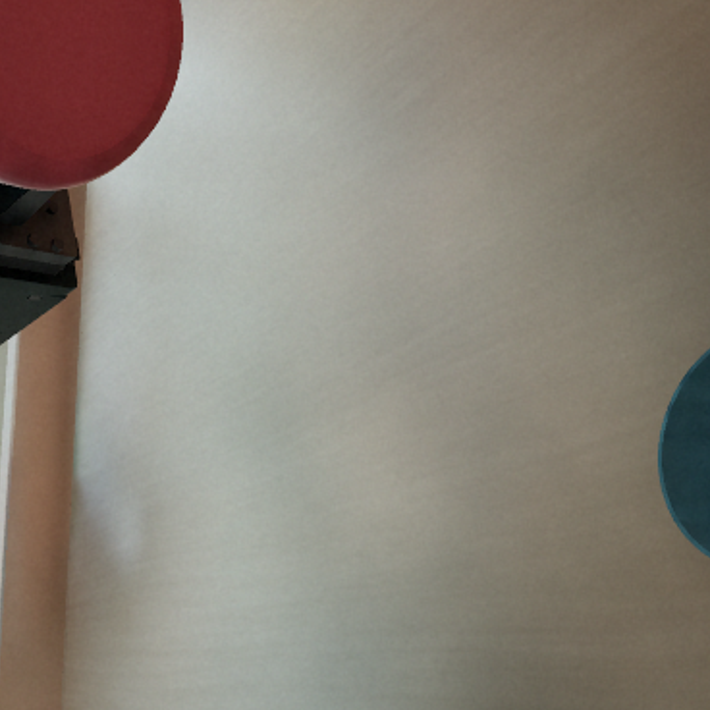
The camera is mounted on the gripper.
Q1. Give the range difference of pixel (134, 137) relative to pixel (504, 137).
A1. Approx. -14.7 in

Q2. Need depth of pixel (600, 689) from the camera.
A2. Approx. 17.8 in

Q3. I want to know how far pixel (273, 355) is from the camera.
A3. Approx. 29.7 in

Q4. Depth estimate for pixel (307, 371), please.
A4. Approx. 27.9 in

